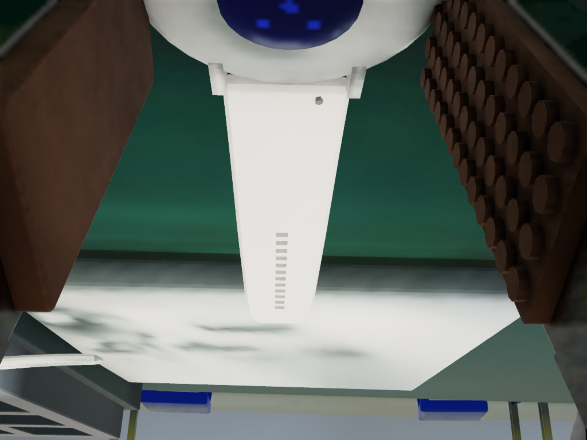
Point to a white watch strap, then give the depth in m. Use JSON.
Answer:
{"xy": [267, 156], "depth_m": 0.126}

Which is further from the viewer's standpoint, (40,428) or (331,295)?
(40,428)

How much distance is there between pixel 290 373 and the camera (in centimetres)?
56.6

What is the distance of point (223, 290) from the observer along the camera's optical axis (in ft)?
1.101

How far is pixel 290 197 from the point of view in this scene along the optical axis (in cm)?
14.0

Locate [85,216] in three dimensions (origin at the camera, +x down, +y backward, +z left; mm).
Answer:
(0, -65, 21)

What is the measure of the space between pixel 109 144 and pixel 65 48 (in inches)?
0.68

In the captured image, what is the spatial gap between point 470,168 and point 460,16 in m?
0.019

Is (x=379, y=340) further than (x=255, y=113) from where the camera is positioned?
Yes

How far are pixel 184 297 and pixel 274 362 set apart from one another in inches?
7.54

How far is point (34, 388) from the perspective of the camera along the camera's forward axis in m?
0.441

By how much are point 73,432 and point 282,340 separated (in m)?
0.298

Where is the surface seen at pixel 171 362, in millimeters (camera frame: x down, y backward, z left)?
(118, -530, 100)

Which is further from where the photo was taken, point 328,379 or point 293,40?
point 328,379

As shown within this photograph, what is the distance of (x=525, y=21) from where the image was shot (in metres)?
0.065

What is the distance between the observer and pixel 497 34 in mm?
67

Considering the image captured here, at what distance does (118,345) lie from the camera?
1.537ft

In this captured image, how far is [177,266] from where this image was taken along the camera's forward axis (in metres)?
0.340
